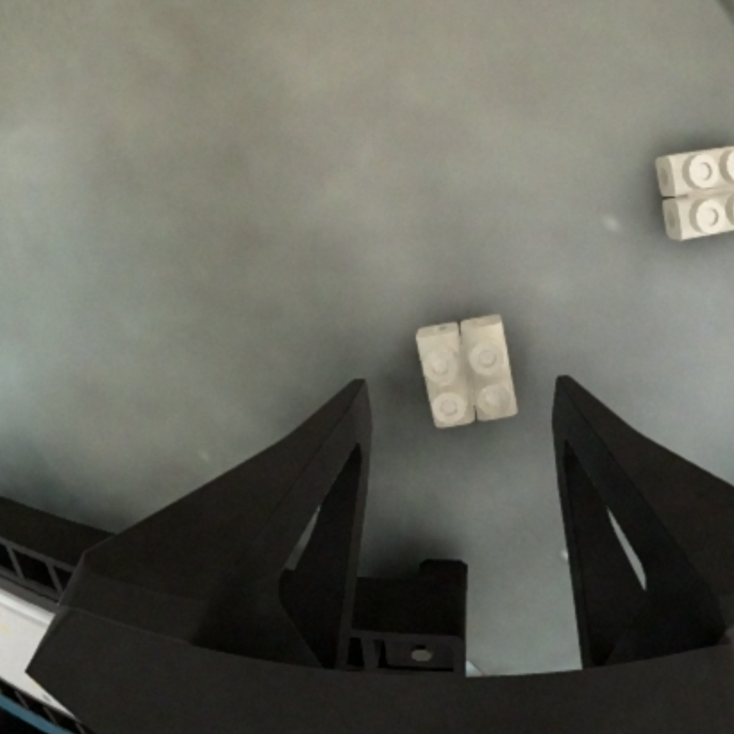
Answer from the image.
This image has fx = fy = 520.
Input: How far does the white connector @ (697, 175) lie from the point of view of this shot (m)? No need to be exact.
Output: 0.09
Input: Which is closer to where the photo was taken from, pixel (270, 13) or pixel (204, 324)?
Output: pixel (270, 13)
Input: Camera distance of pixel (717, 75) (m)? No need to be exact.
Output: 0.10
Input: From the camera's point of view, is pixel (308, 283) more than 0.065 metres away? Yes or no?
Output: yes
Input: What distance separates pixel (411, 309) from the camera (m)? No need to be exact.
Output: 0.13
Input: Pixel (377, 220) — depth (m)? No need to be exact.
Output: 0.13
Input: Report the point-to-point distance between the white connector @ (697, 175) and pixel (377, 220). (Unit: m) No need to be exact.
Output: 0.08
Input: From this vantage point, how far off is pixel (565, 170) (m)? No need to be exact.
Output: 0.11
